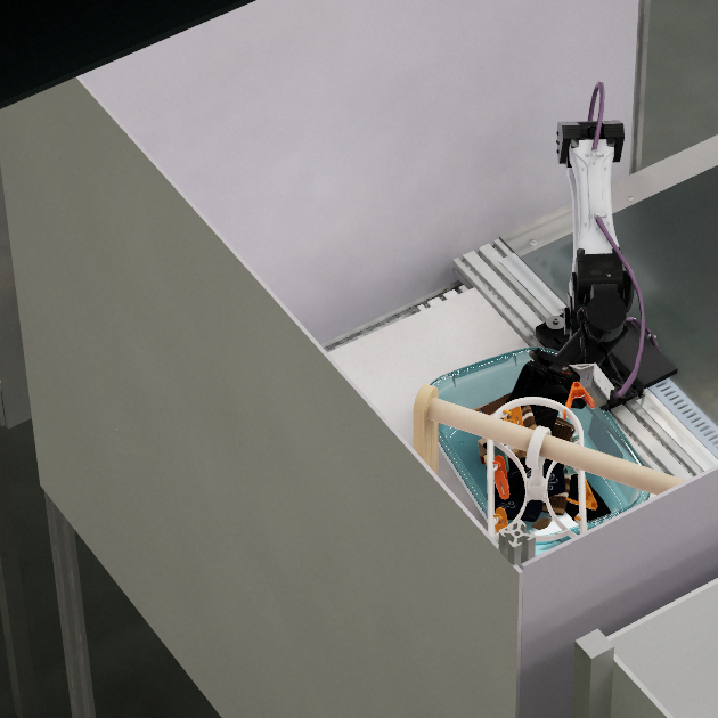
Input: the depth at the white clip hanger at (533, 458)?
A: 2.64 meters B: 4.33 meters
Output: B
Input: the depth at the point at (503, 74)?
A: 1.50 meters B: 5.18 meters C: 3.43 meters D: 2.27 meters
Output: B
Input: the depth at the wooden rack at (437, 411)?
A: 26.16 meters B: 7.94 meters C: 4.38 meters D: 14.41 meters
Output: C
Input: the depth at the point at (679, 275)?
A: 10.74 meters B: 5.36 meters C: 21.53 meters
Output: B
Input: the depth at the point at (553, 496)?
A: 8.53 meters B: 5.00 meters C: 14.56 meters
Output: B
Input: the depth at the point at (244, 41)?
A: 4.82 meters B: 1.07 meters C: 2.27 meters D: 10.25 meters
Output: A
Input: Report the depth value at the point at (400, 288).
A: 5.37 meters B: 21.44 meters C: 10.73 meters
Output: A
